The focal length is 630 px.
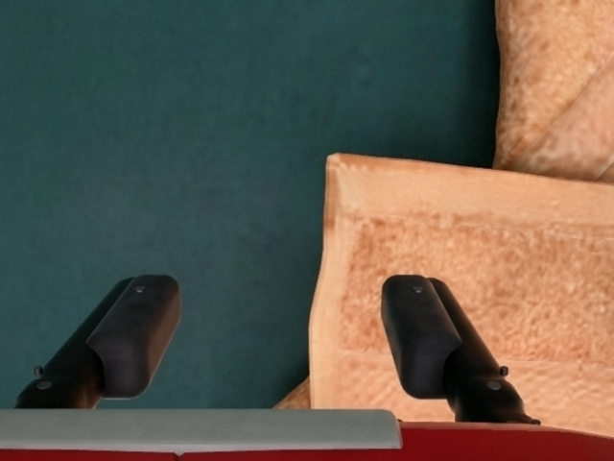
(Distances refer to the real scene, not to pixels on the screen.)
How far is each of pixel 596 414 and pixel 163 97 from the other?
0.181m

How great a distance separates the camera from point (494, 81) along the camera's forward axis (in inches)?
8.83

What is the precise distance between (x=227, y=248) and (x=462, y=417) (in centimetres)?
16.4

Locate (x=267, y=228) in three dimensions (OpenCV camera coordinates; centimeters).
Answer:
(-1.5, -0.1, 23.9)

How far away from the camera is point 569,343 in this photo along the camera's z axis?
201 millimetres

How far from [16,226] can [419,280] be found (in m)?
0.175

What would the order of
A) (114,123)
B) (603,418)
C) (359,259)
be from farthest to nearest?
1. (114,123)
2. (603,418)
3. (359,259)

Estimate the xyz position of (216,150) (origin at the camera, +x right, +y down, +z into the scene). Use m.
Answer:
(-0.033, -0.029, 0.230)

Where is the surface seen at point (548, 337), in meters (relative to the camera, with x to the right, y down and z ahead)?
(0.076, 0.034, 0.200)

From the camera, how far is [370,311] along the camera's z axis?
0.620 feet

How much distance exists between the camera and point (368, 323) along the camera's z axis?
189 millimetres

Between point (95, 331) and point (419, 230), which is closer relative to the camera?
point (95, 331)

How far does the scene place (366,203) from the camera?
0.181 meters

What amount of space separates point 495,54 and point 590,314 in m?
0.094

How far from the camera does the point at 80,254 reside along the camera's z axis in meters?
0.241

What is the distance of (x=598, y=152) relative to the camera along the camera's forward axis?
0.627 ft

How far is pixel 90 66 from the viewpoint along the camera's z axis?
0.222 m

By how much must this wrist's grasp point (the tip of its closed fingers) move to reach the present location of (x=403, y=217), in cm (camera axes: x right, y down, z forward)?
(3.8, -1.5, 5.5)

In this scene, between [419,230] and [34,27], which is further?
[34,27]

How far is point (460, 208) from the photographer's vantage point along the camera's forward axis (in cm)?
18.8

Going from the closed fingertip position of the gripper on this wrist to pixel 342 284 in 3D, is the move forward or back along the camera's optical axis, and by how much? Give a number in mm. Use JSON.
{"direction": "forward", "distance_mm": 51}

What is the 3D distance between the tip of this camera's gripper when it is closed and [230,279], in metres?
0.115

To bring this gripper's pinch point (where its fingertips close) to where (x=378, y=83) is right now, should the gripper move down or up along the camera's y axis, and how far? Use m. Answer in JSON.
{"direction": "up", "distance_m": 0.063}

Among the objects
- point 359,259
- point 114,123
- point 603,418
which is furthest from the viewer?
point 114,123

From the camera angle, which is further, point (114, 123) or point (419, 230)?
point (114, 123)

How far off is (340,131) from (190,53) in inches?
2.33
